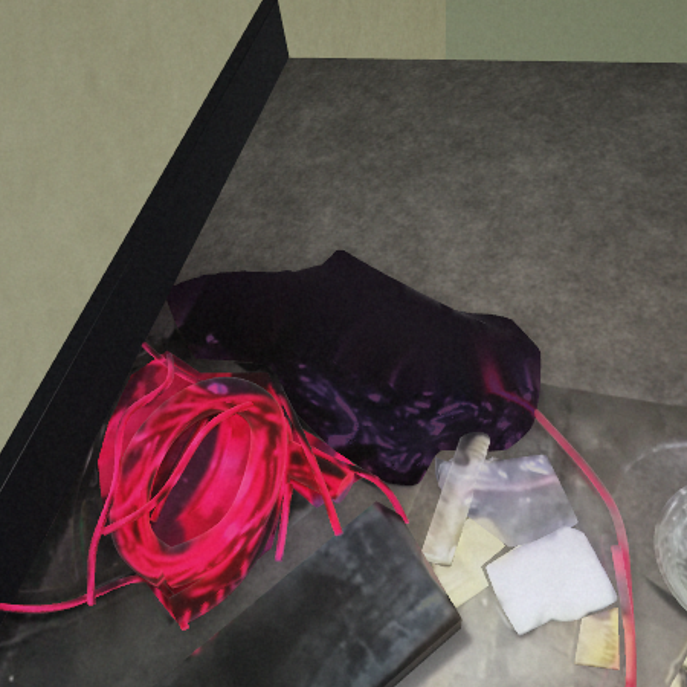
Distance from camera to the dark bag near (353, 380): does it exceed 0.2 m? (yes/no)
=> Yes
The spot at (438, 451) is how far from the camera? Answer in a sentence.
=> In this image, the depth of the spot at (438, 451) is roughly 0.409 m.
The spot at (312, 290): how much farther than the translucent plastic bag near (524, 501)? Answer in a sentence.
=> Taking the translucent plastic bag near (524, 501) as the reference, the spot at (312, 290) is farther away by 0.106 m.
